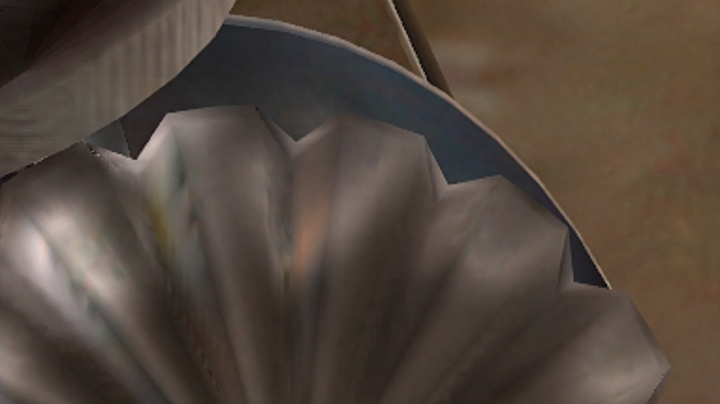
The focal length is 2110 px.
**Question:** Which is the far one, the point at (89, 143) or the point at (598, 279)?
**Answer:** the point at (598, 279)

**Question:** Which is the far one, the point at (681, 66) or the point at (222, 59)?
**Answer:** the point at (681, 66)

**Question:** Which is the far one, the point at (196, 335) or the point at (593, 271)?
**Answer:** the point at (593, 271)

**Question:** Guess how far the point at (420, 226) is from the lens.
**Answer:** ~28.6 cm

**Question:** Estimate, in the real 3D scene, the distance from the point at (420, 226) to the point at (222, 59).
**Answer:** ~3.7 cm

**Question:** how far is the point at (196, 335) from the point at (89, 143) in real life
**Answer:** ~2.9 cm

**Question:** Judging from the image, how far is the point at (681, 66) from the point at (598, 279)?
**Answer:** ~17.7 cm

